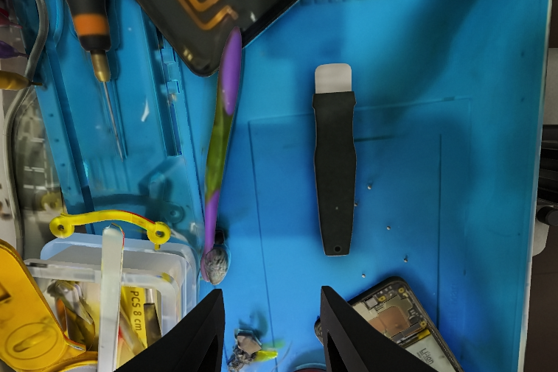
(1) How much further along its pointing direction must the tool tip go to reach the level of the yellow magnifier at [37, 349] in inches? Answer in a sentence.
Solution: The approach-axis offset between the TCP and the yellow magnifier at [37, 349] is 1.7 in.
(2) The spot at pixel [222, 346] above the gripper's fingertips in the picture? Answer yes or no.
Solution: No.
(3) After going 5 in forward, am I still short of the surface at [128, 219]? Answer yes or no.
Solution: No
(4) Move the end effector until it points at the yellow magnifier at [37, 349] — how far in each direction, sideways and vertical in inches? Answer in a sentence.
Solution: To face the yellow magnifier at [37, 349] head-on, the hand should translate 5.2 in left and 2.9 in down.
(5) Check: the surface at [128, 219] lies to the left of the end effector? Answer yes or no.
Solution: Yes
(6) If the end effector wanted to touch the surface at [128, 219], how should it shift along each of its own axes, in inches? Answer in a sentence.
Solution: In the gripper's frame, the offset from the fingertips to the surface at [128, 219] is 3.4 in left, 0.5 in down and 3.4 in forward.
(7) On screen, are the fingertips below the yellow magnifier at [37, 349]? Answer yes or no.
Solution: No.
